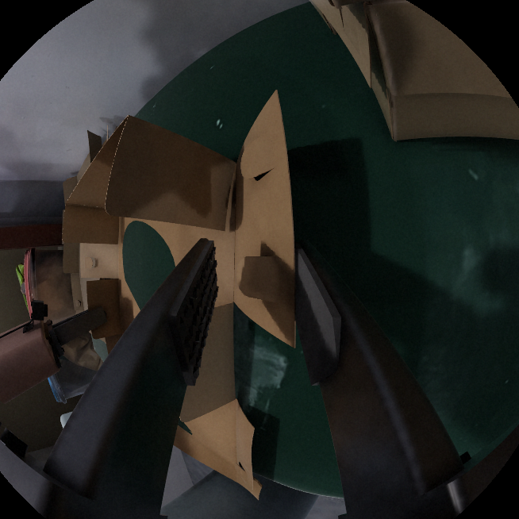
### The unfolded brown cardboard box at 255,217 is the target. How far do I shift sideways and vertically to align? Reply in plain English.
Aiming the tool tip at the unfolded brown cardboard box at 255,217 without moving forward requires 0.0 in to the right and 0.6 in up.

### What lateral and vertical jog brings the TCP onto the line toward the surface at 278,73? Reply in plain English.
Along its own axes, the gripper should go toward the surface at 278,73 by 0.8 in to the right and 5.1 in up.

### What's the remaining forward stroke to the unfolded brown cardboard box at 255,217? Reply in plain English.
The forward distance from the fingertips along the tool axis to the unfolded brown cardboard box at 255,217 is 1.0 in.

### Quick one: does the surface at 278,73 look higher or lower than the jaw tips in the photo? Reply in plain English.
In the photo, the surface at 278,73 appears higher than the jaw tips.

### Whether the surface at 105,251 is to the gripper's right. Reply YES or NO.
NO

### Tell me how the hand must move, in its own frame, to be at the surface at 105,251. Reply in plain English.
The TCP reaches the surface at 105,251 after a tool-frame translation of 9.2 in to the left, 2.4 in down and 7.8 in forward.

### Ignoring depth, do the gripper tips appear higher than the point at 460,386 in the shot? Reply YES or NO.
YES.

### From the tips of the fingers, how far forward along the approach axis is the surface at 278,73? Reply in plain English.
The axial distance from the jaws to the surface at 278,73 is 4.0 in.

